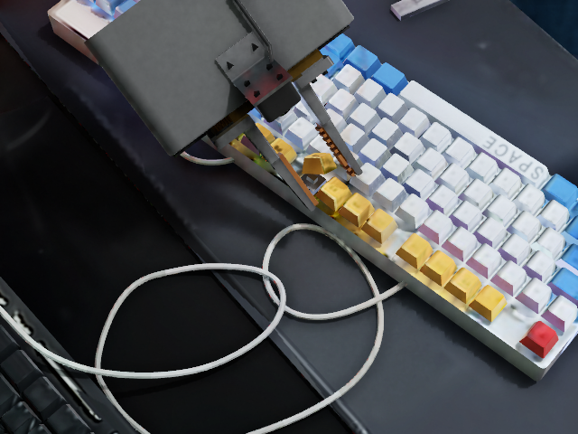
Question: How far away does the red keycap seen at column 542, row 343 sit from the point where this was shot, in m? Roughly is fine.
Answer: 0.66 m

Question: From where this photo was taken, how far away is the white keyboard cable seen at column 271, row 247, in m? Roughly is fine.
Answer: 0.73 m

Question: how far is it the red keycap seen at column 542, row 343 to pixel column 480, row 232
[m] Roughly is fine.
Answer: 0.08 m

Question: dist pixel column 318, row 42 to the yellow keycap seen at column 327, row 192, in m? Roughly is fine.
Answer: 0.10 m

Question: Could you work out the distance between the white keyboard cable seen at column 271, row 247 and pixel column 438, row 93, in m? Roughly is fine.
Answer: 0.17 m

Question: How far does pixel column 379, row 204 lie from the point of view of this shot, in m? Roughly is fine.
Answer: 0.73 m

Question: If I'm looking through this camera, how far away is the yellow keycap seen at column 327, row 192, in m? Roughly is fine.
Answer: 0.71 m

